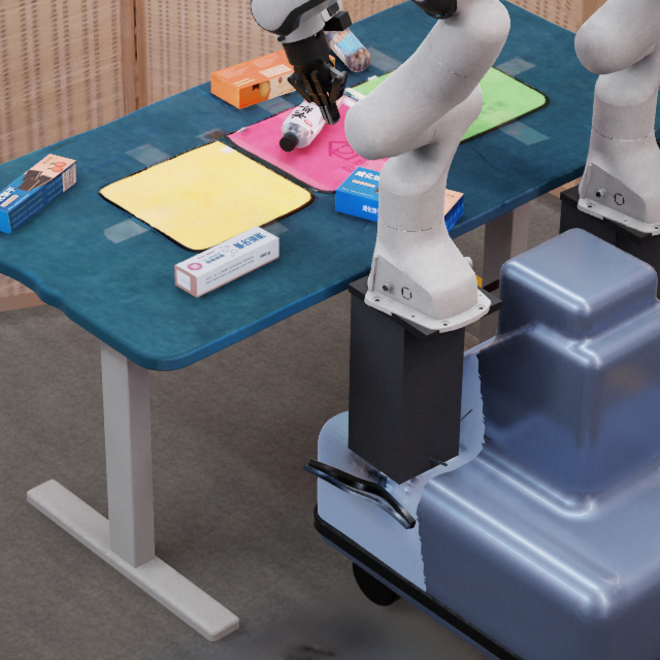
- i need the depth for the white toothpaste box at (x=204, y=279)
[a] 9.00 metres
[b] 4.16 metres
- [b]
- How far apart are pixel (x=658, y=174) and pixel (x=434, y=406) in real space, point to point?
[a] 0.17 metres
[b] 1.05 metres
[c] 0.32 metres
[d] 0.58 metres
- [d]
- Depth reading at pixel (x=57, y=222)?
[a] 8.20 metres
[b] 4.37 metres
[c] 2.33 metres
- [b]
